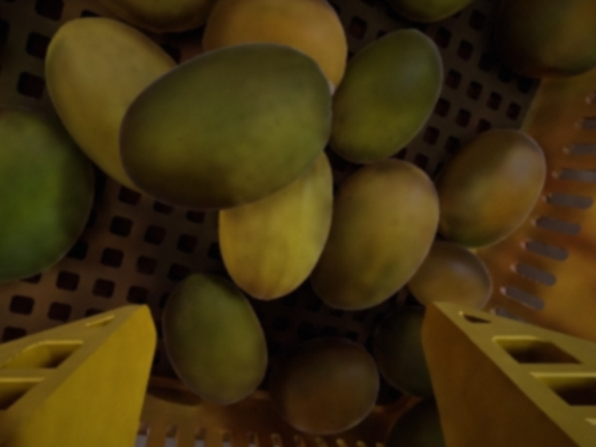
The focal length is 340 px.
Does the dark green mango near column 202, row 128 lie left or right of the jaws?
Easy: left.
How far forward along the gripper's axis does the mango near column 9, row 201 sit relative to the gripper's fingertips?
About 4.7cm.
Hey, is the spot at column 534, row 226 within 39cm of your fingertips right now? Write 1 for yes and 0 for no.
1
Left of the end effector or right of it, where's the mango near column 9, row 201?
I'm going with left.
